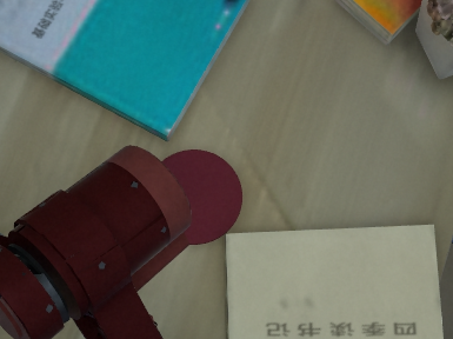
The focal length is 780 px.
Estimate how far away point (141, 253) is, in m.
0.38
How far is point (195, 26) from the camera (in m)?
0.73
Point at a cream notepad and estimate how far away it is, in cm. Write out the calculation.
Pixel: (366, 314)
Edge pixels: (227, 305), (439, 298)
Apparent span = sqrt((439 - 227)^2 + (305 - 298)^2) = 212 px
True span ≈ 18.4 cm
Depth = focal length * true span / apparent span = 780 * 18.4 / 212 = 67.7 cm
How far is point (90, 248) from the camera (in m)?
0.35
